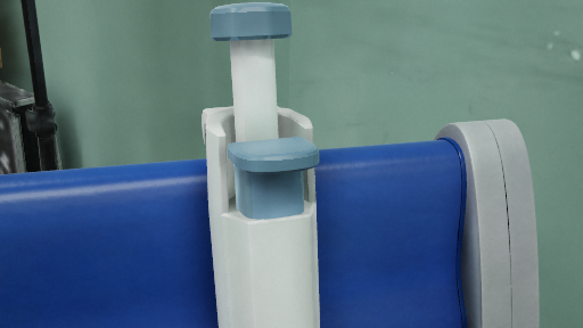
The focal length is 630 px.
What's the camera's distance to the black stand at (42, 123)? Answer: 84.3 centimeters.
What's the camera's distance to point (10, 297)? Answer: 14.6 centimeters.
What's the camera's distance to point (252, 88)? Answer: 13.8 centimeters.
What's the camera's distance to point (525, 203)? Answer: 17.7 centimeters.
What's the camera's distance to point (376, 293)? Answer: 17.6 centimeters.
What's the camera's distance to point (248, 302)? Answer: 13.5 centimeters.
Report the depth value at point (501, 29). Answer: 65.3 centimeters.
